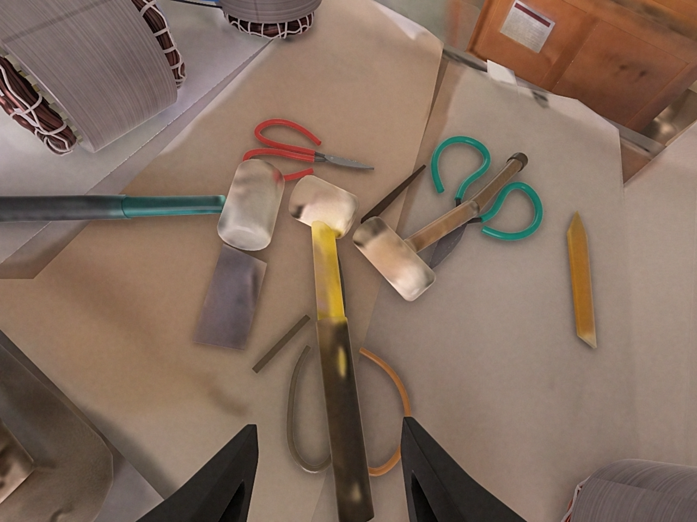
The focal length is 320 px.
distance camera the green handled scissors at (439, 251)
A. 34 mm
B. 157 mm
C. 73 mm
D. 337 mm
=> D. 337 mm
distance camera the purple strip at (216, 317)
A. 286 mm
B. 181 mm
=> A. 286 mm
distance camera the teal handled mallet at (254, 187)
A. 1404 mm
B. 296 mm
C. 136 mm
D. 644 mm
=> B. 296 mm
distance camera the red handled scissors at (352, 163)
A. 197 mm
B. 379 mm
C. 102 mm
=> B. 379 mm
distance camera the wooden handled mallet at (383, 252)
A. 196 mm
B. 297 mm
C. 129 mm
=> B. 297 mm
distance camera the surface at (164, 408)
A. 1577 mm
B. 858 mm
C. 467 mm
D. 254 mm
=> D. 254 mm
whether the surface at (278, 103) is farther from the viewer than the surface at (111, 166)
A. Yes
B. No
=> A. Yes
